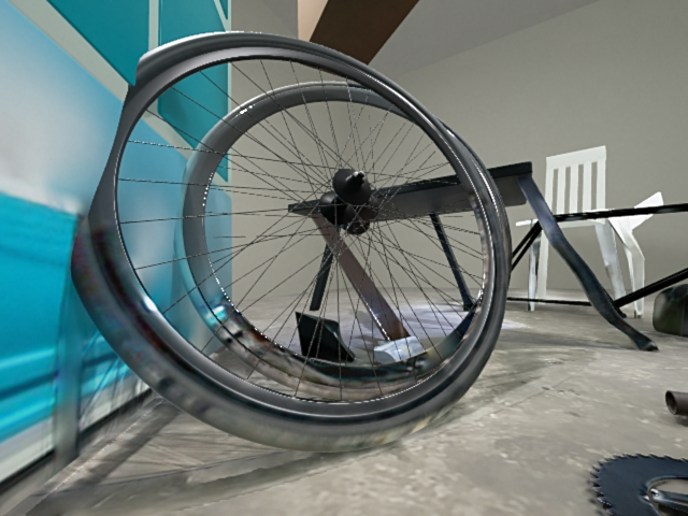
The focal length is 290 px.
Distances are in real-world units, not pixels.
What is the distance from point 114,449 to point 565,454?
0.518 meters

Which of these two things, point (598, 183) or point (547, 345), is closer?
point (547, 345)

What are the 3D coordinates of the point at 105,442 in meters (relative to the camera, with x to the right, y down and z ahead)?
(-0.297, 0.230, 0.358)

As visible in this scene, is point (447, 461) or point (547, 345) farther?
point (547, 345)

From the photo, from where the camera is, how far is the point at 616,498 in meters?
0.247

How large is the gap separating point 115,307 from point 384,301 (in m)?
0.672

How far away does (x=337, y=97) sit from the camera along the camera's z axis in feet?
2.085

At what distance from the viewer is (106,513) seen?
0.250 m

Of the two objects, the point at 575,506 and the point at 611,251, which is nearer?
the point at 575,506

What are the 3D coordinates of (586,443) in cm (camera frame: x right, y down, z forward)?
(28.2, 21.6, 33.4)

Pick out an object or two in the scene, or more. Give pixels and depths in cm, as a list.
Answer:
- bicycle crankset (618, 485): 26.2 cm
- black bicycle wheels (103, 257): 28.9 cm
- low dark stand (517, 176): 83.5 cm

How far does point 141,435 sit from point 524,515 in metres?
0.432

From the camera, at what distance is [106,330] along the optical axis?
0.267 meters

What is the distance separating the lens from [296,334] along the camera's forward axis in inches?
37.88

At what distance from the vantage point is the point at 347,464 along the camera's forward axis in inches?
12.05

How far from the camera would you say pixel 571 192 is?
1580 mm

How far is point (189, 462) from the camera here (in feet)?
1.035

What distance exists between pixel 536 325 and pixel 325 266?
3.111ft
